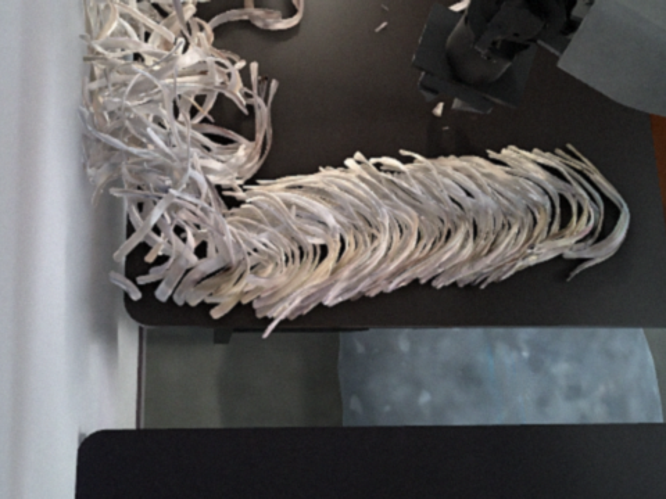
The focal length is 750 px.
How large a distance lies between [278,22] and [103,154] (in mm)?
230

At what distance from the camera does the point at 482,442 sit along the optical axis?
0.70m

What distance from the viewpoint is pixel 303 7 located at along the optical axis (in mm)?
776

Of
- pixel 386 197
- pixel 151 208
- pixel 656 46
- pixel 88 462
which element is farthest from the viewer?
pixel 386 197

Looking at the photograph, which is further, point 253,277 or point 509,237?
point 509,237

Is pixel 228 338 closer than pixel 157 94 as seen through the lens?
No

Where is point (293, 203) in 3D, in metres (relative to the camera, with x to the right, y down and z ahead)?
(-0.038, -0.045, 0.719)

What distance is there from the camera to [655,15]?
1.628ft

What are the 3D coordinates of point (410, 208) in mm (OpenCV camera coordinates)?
(74, -40, 727)

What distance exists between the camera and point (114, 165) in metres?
0.66

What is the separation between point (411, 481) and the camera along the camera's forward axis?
2.226 ft

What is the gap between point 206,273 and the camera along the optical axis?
68.1 centimetres

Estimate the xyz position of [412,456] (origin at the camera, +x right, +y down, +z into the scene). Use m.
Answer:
(0.072, 0.189, 0.684)

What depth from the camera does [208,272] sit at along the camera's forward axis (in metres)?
0.68

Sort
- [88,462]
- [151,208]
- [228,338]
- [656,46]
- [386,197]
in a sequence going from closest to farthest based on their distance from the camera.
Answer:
[656,46] < [88,462] < [151,208] < [386,197] < [228,338]

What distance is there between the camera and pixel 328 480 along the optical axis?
26.21 inches

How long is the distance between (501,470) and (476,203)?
0.25m

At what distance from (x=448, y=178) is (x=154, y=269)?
29.8 cm

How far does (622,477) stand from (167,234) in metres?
0.48

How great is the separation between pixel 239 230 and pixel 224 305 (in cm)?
7.0

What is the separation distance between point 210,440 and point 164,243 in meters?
0.18

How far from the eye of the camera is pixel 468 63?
638mm
